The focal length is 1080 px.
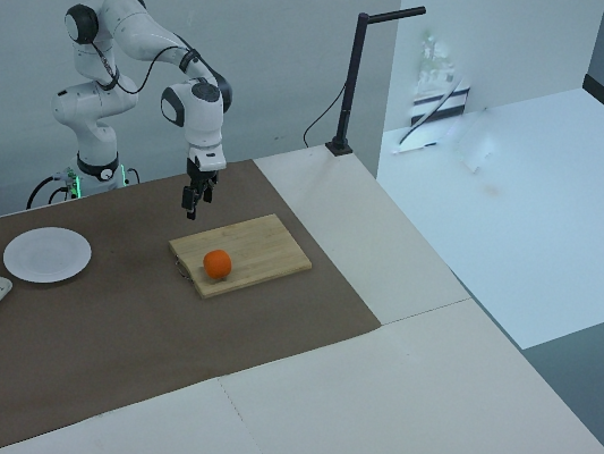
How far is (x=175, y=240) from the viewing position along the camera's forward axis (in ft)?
9.726

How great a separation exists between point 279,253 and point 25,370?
0.753 m

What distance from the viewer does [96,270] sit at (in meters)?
2.869

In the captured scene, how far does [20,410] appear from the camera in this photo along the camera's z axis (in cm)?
247.5

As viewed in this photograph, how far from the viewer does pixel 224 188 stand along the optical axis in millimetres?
3192

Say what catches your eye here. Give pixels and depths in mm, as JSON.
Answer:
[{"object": "orange", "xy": [215, 266], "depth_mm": 2804}, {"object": "light wooden cutting board", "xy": [266, 235], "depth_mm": 3008}, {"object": "white plate", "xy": [61, 261], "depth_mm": 2877}]

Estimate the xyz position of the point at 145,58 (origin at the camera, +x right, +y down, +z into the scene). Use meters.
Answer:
(-0.394, -0.424, 2.724)

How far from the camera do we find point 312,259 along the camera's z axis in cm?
296.7

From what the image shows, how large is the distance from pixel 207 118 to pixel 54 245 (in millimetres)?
657

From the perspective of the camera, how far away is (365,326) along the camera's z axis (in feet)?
9.131

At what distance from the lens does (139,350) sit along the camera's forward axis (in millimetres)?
2650

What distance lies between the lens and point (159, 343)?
2673mm

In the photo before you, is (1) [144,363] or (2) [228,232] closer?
(1) [144,363]

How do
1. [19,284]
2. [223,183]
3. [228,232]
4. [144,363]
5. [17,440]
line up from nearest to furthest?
[17,440], [144,363], [19,284], [228,232], [223,183]

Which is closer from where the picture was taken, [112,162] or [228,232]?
[228,232]

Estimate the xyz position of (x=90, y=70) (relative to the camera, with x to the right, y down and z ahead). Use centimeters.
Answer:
(-58.3, -42.9, 298.0)

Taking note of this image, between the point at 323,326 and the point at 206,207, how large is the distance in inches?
22.63

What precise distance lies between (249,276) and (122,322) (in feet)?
1.187
